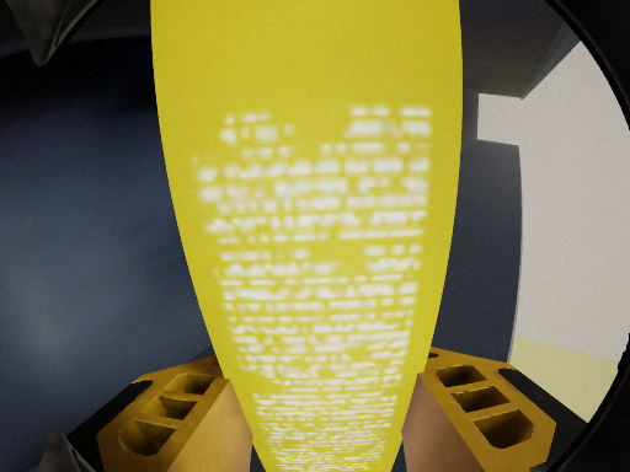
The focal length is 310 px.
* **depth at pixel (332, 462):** 9.2 centimeters
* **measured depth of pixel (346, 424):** 7.9 centimeters
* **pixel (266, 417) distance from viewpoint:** 7.8 centimeters
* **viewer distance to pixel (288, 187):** 5.0 centimeters
